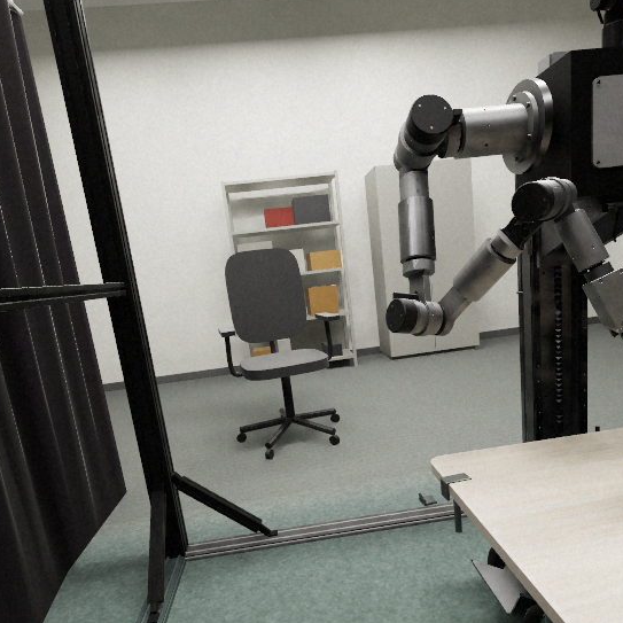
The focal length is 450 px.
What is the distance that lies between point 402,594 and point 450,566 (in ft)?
0.650

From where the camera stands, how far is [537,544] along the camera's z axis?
479mm

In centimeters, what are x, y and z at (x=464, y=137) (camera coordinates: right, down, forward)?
(27.3, -30.5, 82.7)

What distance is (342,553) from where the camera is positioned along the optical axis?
4.757 ft

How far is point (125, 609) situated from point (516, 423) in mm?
2043

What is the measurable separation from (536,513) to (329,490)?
1479 mm

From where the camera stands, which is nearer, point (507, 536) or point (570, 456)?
point (507, 536)

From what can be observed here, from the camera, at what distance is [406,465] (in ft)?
6.740

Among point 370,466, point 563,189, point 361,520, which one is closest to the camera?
point 563,189

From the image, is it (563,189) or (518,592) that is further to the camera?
(518,592)

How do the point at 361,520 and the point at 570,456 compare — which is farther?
the point at 361,520

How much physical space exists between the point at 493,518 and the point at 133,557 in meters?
1.520

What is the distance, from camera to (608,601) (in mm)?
385

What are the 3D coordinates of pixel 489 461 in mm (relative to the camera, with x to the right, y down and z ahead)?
(291, 246, 699)

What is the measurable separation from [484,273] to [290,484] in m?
1.588

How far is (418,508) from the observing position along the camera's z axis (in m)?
1.631

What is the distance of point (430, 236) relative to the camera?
0.835 m

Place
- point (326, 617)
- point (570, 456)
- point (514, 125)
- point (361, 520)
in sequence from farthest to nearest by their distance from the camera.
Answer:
point (361, 520) > point (326, 617) > point (514, 125) > point (570, 456)

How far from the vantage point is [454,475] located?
0.663 m

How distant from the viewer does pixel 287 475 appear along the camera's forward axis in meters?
2.106

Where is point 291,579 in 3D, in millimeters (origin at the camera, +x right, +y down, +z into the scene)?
(-60, 859, 1349)

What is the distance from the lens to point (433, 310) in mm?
801

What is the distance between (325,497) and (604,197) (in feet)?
4.975
